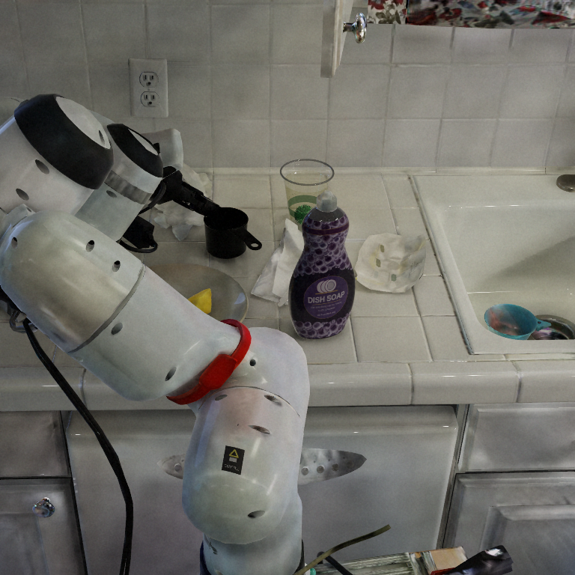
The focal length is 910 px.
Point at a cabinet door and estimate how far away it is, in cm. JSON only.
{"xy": [337, 27], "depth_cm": 95.1}
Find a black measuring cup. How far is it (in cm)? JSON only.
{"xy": [220, 241], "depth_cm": 152.1}
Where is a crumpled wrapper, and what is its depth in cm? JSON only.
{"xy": [390, 258], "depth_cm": 155.9}
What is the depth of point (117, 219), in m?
1.25
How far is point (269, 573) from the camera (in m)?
0.97
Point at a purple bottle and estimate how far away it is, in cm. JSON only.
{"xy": [314, 318], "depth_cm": 134.8}
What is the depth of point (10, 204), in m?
0.84
